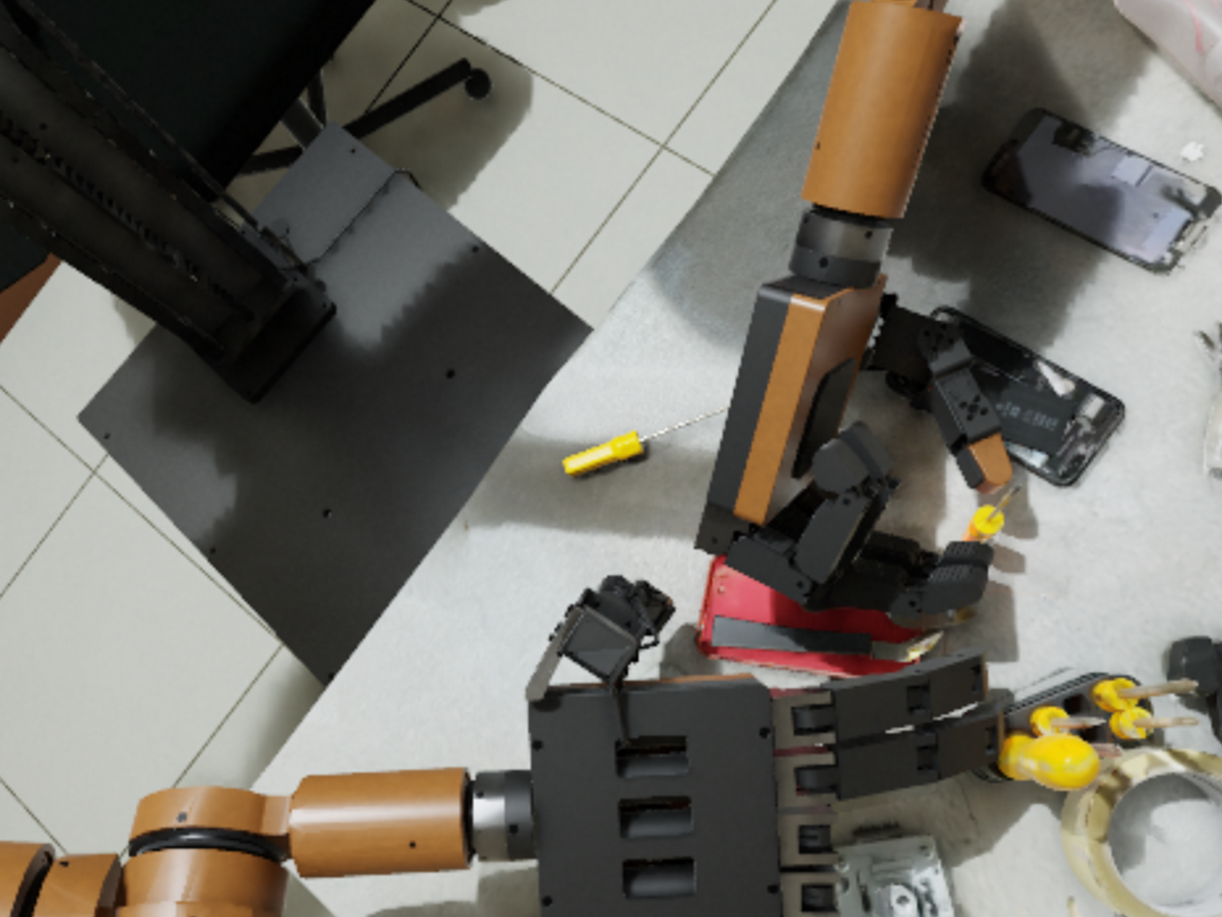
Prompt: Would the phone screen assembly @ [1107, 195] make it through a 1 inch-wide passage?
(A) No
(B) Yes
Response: A

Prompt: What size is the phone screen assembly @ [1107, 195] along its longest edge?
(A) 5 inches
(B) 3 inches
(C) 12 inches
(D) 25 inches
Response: A

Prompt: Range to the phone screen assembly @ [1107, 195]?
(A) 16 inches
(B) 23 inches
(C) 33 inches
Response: B

